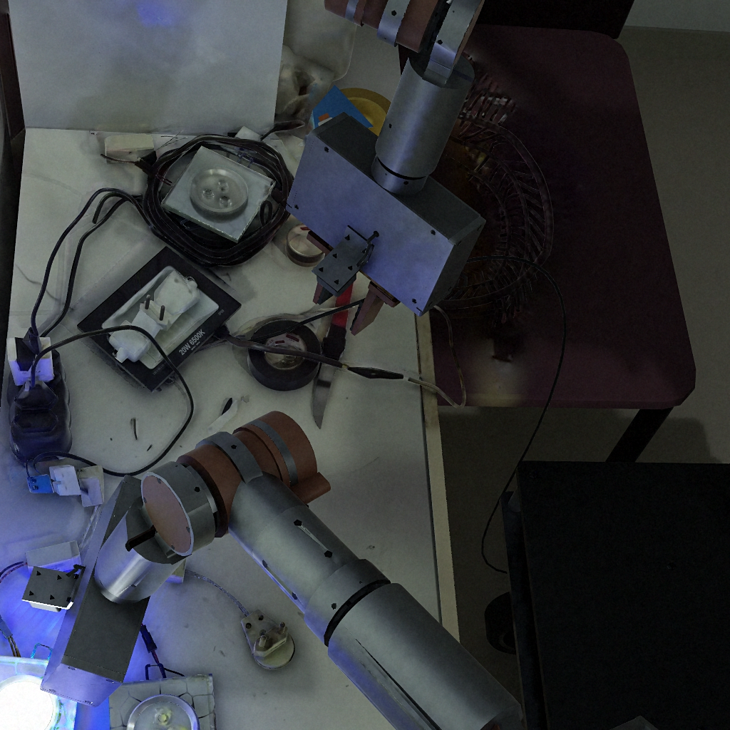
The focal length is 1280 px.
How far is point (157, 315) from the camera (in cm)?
114.8
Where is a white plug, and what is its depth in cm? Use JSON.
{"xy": [178, 296], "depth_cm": 116.2}
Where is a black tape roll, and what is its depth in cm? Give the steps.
Location: (277, 381)
Edges: (248, 366), (313, 378)
Span in pixels = sqrt((313 - 248)**2 + (378 - 366)**2) = 66 px
Physical span ~ 6.0 cm
Distance from the camera = focal length * physical span / span in pixels = 1280 * 6.0 / 66 = 116.4 cm
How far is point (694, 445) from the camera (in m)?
2.08
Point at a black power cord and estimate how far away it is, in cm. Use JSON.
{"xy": [185, 385], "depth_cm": 115.2}
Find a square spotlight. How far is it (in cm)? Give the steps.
Location: (228, 213)
Edges: (185, 169), (253, 217)
Span in pixels = sqrt((253 - 185)**2 + (217 - 169)**2) = 83 px
Physical span ~ 8.6 cm
Distance from the camera = focal length * physical span / span in pixels = 1280 * 8.6 / 83 = 132.6 cm
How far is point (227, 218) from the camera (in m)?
1.24
